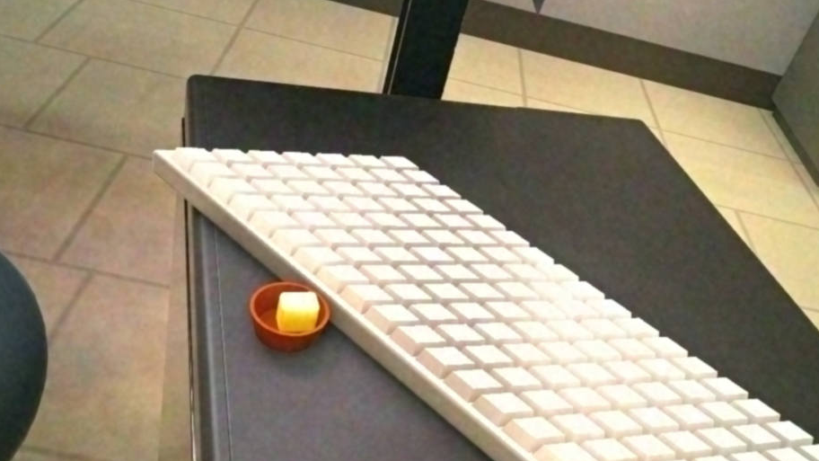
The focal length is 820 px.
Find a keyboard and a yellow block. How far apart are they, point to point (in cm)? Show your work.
Keyboard: pixel (370, 228), depth ≈ 49.3 cm
Yellow block: pixel (301, 305), depth ≈ 42.9 cm
Offset across the image ≈ 5.4 cm
Depth offset = 49.3 − 42.9 = 6.4 cm
Distance = √(offset across the image² + depth offset²) = √(5.4² + 6.4²) = 8.4 cm
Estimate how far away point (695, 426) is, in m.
0.423
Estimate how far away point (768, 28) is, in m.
2.165
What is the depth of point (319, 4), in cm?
213.8
